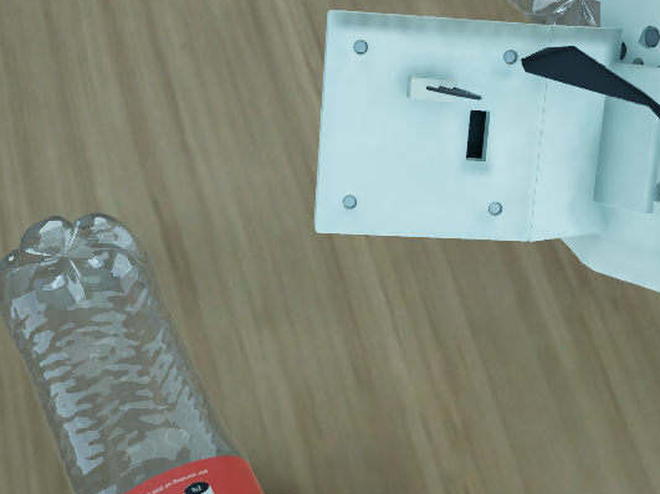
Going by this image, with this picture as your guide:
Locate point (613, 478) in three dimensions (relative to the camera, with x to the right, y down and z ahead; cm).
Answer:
(10.3, 8.4, 39.3)

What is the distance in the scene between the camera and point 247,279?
1.526 feet

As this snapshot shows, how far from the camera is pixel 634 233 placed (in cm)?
26.3

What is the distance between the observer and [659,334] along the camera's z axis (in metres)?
0.41

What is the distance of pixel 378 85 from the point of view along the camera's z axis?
0.784 feet

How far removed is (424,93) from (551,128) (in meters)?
0.03

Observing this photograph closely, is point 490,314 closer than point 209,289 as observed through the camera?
Yes

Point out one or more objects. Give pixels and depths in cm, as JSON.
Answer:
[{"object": "clear bottle", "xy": [116, 408], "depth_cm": 38.7}]

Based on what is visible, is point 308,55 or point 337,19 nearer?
point 337,19

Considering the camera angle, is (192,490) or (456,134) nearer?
(456,134)

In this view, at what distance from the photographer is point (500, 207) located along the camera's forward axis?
251mm

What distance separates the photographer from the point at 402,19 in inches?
9.28

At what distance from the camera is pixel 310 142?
0.48m

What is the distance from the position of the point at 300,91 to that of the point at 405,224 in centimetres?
26.1

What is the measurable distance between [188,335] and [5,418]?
0.284ft

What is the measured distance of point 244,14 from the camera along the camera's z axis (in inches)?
20.65

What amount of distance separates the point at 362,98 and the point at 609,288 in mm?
215

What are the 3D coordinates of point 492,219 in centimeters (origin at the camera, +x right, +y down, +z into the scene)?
(3.8, -0.6, 24.9)
